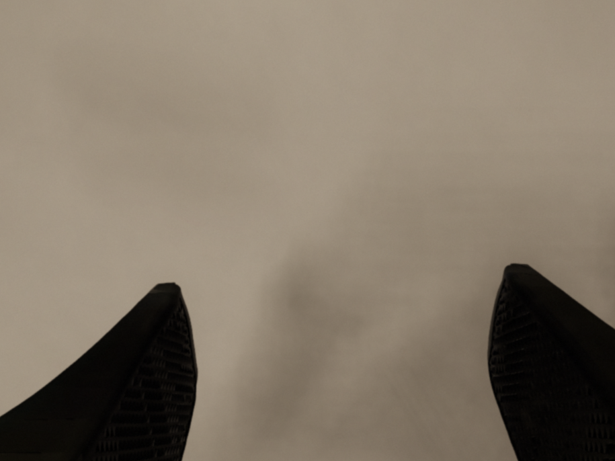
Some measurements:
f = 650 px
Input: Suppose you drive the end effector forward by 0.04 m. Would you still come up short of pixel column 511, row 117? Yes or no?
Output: Yes.
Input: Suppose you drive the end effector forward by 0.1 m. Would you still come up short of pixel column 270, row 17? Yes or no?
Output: No.
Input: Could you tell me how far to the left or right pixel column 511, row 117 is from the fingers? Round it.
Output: Right: 2 in.
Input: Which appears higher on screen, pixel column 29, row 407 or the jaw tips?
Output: The jaw tips.
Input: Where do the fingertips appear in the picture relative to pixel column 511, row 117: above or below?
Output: Below.
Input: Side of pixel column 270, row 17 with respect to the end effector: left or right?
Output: Left.
